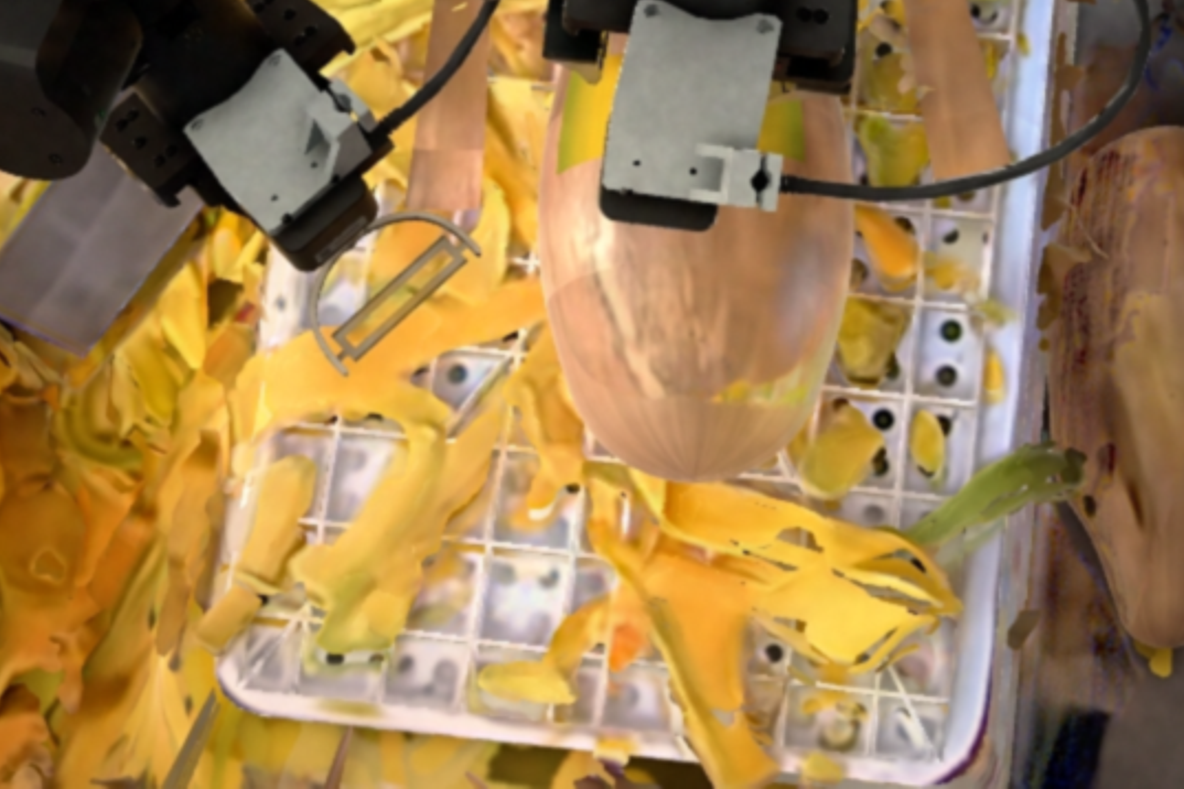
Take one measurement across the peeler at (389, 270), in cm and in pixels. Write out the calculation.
Physical span: about 7.7 cm
Endpoints: (315, 338), (447, 219)
Span in pixels = sqrt((447 - 315)^2 + (338 - 219)^2) = 178 px
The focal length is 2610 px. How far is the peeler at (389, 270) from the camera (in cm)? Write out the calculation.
Distance from the camera = focal length * physical span / span in pixels = 2610 * 7.7 / 178 = 112.9 cm
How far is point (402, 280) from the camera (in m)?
1.145
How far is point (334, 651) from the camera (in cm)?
113.9
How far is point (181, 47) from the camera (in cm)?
102.9
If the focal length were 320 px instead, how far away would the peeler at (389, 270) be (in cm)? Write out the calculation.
Distance from the camera = focal length * physical span / span in pixels = 320 * 7.7 / 178 = 13.8 cm
